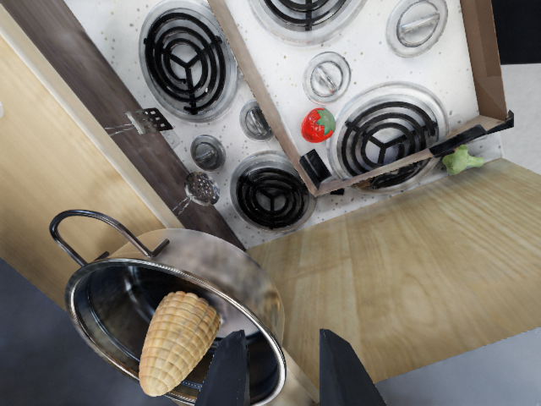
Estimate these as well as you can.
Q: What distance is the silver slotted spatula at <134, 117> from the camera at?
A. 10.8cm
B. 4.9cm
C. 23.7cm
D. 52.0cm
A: C
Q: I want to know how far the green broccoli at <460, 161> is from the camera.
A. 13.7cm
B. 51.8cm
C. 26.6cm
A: C
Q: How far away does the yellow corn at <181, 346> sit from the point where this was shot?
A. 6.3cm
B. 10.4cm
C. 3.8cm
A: B
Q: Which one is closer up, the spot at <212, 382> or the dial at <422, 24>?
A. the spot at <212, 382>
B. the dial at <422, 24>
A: A
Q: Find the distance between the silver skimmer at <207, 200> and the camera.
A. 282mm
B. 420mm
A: A
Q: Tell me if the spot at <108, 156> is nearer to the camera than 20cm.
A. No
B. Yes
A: B
